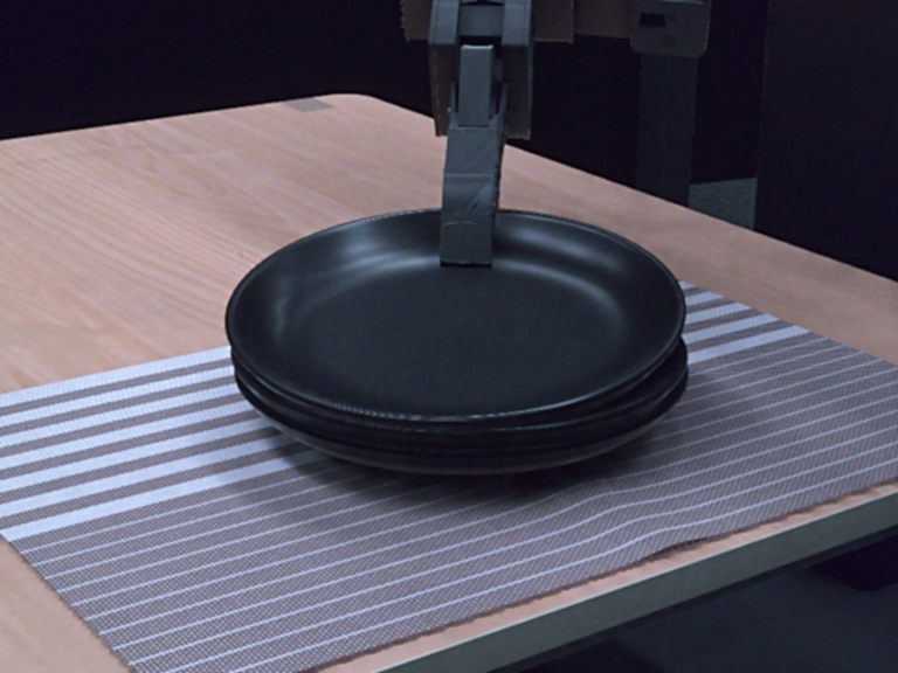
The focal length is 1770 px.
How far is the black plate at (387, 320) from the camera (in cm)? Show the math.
Real span ~ 20.9 cm
Opposite edges: (224, 318), (686, 318)
Span in the image = 686 - 224 = 462 px
Depth = focal length * real span / span in the image = 1770 * 20.9 / 462 = 80.1 cm
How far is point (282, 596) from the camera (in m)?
0.67
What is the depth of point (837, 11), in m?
1.22
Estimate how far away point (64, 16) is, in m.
2.17
